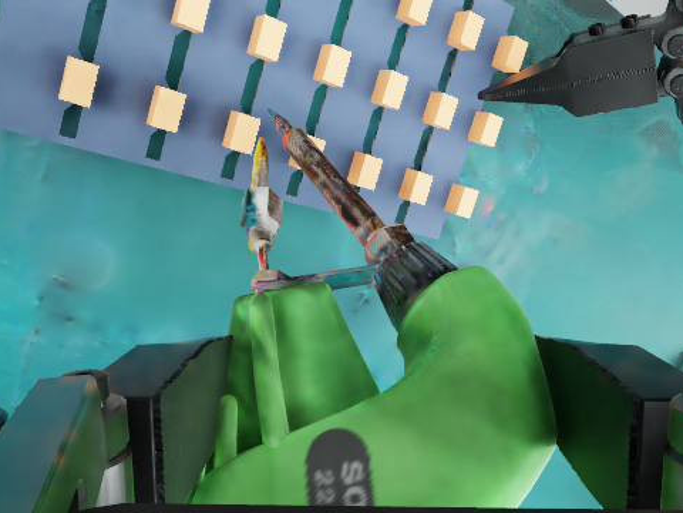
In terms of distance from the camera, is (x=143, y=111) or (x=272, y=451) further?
(x=143, y=111)

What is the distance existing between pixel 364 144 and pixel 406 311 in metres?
0.105

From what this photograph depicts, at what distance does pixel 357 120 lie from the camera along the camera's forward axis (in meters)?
0.209

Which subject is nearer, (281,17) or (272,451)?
(272,451)

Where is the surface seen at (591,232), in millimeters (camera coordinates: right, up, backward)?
(126, 12, -288)

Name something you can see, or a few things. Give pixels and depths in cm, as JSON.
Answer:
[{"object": "green soldering gun", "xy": [286, 391], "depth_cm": 11.6}]

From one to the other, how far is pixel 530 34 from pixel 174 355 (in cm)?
20.5

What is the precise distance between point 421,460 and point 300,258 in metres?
0.124

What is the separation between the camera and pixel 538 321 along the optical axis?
288 millimetres

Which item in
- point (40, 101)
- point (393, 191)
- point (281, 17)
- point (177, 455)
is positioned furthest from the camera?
point (393, 191)

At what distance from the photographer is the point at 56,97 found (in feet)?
0.540

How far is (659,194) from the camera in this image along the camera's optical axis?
0.304m

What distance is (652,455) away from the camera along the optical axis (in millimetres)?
77

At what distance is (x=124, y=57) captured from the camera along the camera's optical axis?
169 millimetres

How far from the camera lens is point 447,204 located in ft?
0.776

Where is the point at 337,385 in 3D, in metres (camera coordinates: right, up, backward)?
(-0.001, -0.026, -0.116)

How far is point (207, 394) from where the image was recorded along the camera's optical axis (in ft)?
0.338

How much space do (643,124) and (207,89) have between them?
0.218 meters
